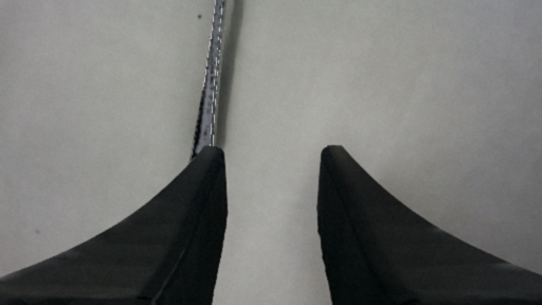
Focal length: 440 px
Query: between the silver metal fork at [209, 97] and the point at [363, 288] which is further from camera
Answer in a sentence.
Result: For the silver metal fork at [209, 97] versus the point at [363, 288], the deeper object is the silver metal fork at [209, 97].
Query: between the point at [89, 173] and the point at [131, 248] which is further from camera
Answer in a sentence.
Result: For the point at [89, 173] versus the point at [131, 248], the deeper object is the point at [89, 173].
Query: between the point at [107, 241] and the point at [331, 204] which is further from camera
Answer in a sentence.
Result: For the point at [107, 241] versus the point at [331, 204], the deeper object is the point at [331, 204].
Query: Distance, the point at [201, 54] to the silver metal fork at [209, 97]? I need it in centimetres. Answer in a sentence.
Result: In the real scene, the point at [201, 54] and the silver metal fork at [209, 97] are separated by 2.5 cm, point to point.
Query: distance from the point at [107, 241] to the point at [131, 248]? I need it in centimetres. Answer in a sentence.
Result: The vector from the point at [107, 241] to the point at [131, 248] has a length of 0.5 cm.
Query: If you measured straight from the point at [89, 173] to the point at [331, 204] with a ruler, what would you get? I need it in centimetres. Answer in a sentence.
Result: The point at [89, 173] and the point at [331, 204] sit about 15.1 cm from each other.
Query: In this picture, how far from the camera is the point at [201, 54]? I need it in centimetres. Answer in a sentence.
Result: The camera sees the point at [201, 54] at a depth of 19.1 cm.
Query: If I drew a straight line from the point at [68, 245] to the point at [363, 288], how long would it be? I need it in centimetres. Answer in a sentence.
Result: The point at [68, 245] and the point at [363, 288] sit about 18.5 cm from each other.
